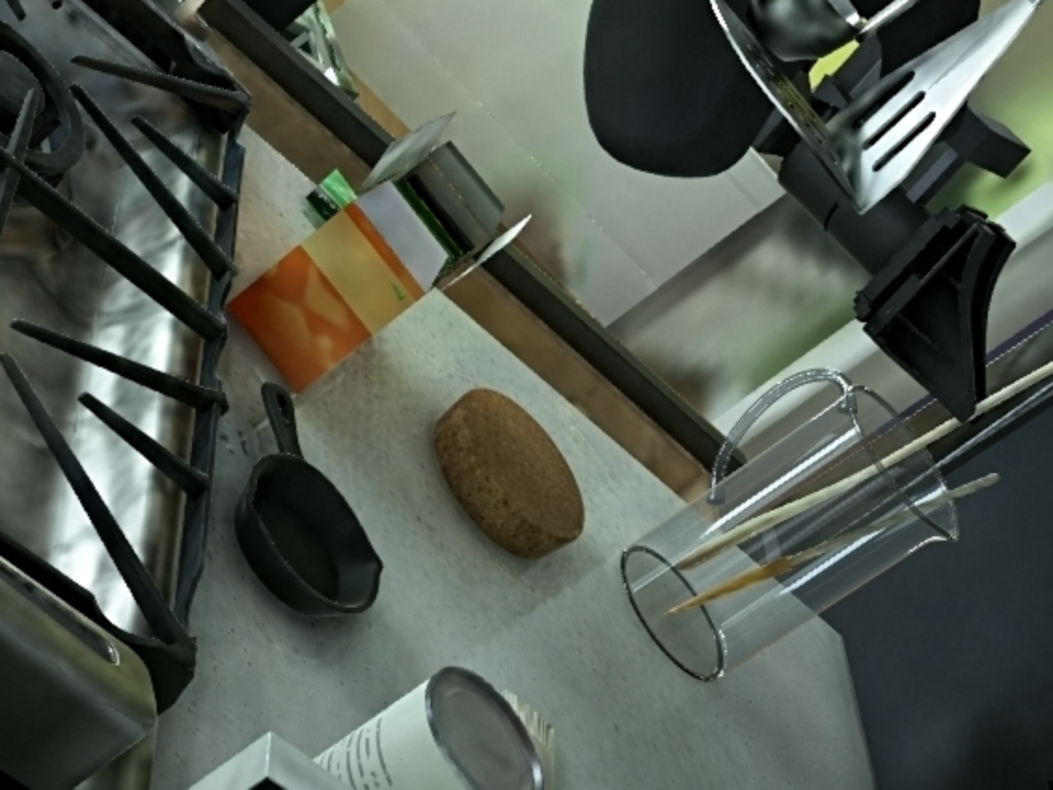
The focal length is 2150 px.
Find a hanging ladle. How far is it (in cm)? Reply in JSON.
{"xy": [815, 12], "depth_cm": 84.1}
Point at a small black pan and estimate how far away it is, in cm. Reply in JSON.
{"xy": [302, 561], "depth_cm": 112.9}
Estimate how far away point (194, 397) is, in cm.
106.4
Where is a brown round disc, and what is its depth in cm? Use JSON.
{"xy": [507, 494], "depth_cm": 130.5}
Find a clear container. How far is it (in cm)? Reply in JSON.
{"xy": [815, 517], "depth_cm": 136.3}
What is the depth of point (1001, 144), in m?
1.361
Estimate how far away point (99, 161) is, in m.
1.293
